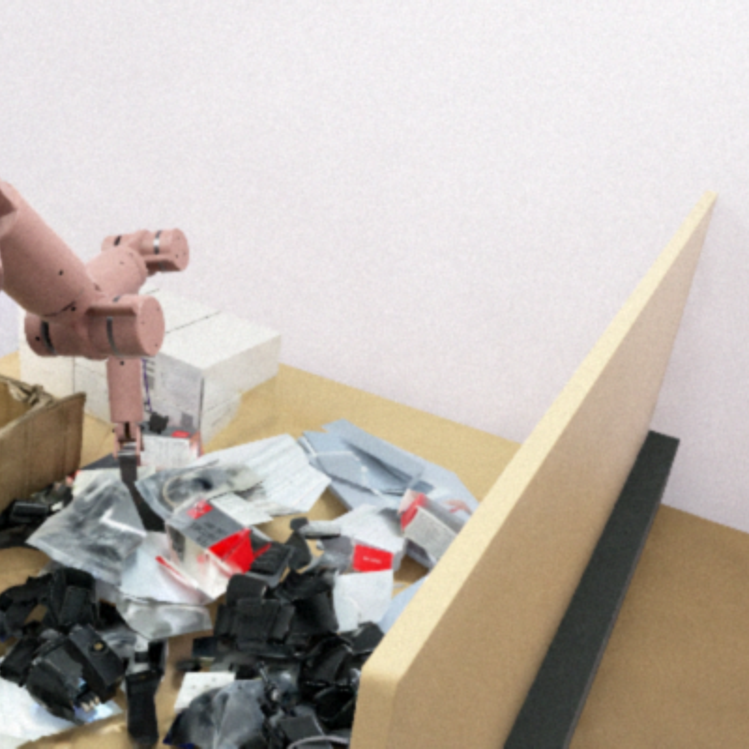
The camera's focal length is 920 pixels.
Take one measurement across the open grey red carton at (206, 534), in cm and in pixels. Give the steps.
Physical span: about 10.7 cm
Edge pixels: (177, 515), (250, 563)
Span in the image = sqrt((250 - 177)^2 + (563 - 515)^2) = 87 px
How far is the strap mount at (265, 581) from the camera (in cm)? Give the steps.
Physical span: about 11.4 cm
Edge pixels: (228, 581), (329, 583)
Span in the image = sqrt((329 - 228)^2 + (583 - 581)^2) = 101 px
Depth = focal length * physical span / span in the image = 920 * 11.4 / 101 = 103.8 cm
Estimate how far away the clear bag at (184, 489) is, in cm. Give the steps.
Physical span: about 14.1 cm
Edge pixels: (144, 499), (256, 473)
Span in the image = sqrt((256 - 144)^2 + (499 - 473)^2) = 115 px
Depth = focal length * physical span / span in the image = 920 * 14.1 / 115 = 112.8 cm
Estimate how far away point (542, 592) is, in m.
0.804
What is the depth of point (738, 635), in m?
1.252
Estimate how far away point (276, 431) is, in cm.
155.6
